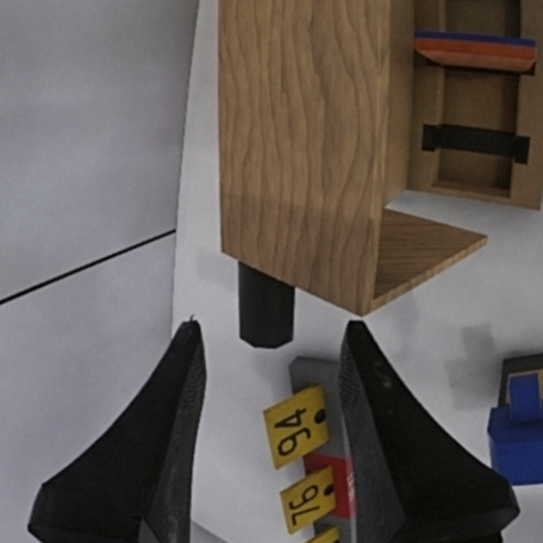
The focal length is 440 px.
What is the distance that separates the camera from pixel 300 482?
331mm

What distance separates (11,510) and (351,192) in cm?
36.8

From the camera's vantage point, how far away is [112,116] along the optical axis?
25.6 centimetres

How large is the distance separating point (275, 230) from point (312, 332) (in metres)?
0.220

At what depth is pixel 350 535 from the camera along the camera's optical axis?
36.6 centimetres

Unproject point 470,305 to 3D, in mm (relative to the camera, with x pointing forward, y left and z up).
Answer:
(259, -125, -23)

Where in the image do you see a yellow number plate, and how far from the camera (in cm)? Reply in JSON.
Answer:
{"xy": [294, 501], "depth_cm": 33.1}

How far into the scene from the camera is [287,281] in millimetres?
118

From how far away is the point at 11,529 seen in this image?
29.0 cm

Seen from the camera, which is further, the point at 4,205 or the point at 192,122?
the point at 192,122

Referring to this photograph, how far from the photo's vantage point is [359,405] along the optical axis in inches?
4.32

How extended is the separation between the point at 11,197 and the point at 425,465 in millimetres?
234

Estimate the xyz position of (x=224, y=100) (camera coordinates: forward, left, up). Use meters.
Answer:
(0.118, 0.013, 0.048)

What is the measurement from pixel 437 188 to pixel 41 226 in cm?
22.6

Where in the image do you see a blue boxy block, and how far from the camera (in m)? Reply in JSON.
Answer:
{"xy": [536, 451], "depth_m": 0.182}

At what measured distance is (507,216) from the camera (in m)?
0.230

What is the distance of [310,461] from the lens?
35.4cm

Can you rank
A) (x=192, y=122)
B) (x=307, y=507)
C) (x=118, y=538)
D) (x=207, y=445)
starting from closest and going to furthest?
(x=118, y=538)
(x=192, y=122)
(x=307, y=507)
(x=207, y=445)

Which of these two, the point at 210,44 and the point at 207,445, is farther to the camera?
the point at 207,445
